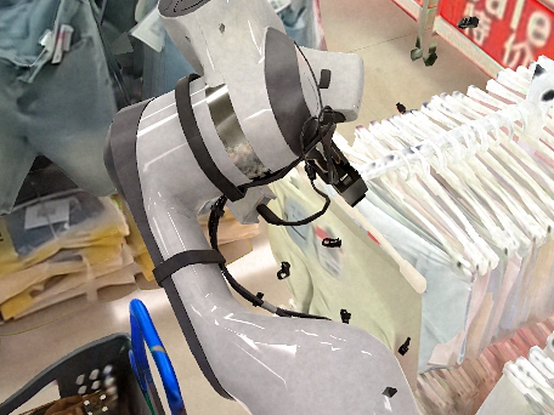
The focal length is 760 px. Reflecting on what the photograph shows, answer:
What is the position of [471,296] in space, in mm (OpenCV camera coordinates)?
(229, 105, 893)

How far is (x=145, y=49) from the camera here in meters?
1.949

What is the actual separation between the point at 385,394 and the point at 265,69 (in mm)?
254

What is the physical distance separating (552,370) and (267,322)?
14.12 inches

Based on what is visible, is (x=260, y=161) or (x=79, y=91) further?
(x=79, y=91)

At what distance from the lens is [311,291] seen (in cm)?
106.3

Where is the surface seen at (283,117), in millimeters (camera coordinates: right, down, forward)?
(5, -68, 571)

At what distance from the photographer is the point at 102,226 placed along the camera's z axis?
2.208 m

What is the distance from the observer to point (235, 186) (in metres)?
0.610

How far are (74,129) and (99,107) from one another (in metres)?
0.078

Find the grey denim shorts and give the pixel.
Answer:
(4, 117)

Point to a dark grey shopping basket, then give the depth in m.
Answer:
(107,370), 1.571 m

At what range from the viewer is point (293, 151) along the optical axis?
1.929ft

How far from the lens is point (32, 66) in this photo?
1647 mm

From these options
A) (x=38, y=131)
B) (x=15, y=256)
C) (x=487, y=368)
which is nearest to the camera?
(x=487, y=368)

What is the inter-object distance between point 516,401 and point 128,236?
163.2 centimetres

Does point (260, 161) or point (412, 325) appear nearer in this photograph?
point (260, 161)

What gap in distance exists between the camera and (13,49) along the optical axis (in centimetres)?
166.6

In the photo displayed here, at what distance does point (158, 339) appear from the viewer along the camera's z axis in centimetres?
128.6

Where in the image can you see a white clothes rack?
(543, 77)
